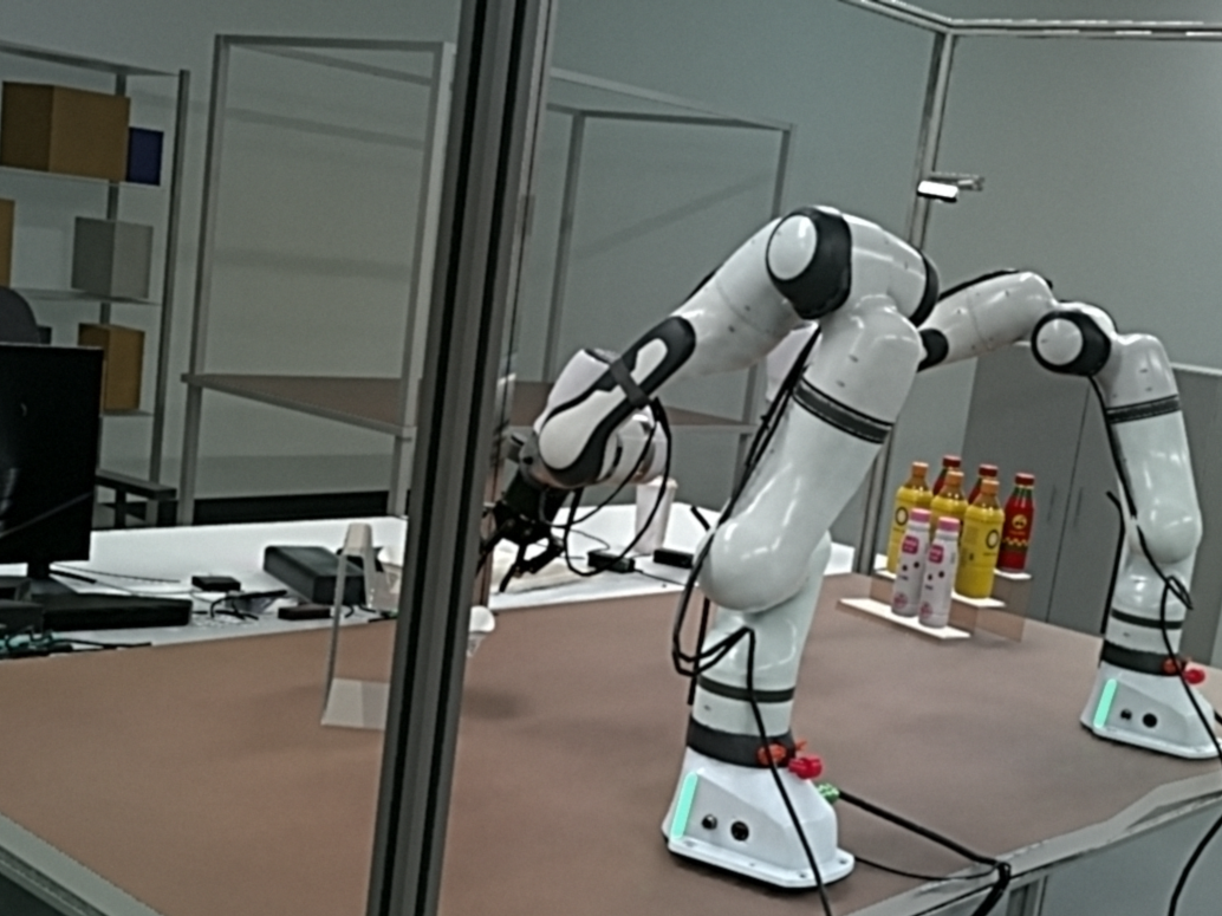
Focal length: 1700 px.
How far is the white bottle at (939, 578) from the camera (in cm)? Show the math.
Physical span ≈ 19.1 cm
Edges: (931, 628), (947, 530)
Span in pixels = √((947 − 931)² + (628 − 530)²) = 99 px
Depth = focal length × physical span ÷ span in pixels = 1700 × 19.1 ÷ 99 = 328.0 cm
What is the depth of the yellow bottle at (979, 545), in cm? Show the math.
Physical span ≈ 20.8 cm
Edges: (969, 599), (989, 493)
Span in pixels = √((989 − 969)² + (599 − 493)²) = 108 px
Depth = focal length × physical span ÷ span in pixels = 1700 × 20.8 ÷ 108 = 327.4 cm
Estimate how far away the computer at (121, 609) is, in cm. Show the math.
Physical span ≈ 23.8 cm
Edges: (42, 613), (193, 606)
Span in pixels = √((193 − 42)² + (613 − 606)²) = 151 px
Depth = focal length × physical span ÷ span in pixels = 1700 × 23.8 ÷ 151 = 267.9 cm
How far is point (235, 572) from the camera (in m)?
3.094
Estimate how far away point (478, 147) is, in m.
1.177
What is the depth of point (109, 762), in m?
2.008
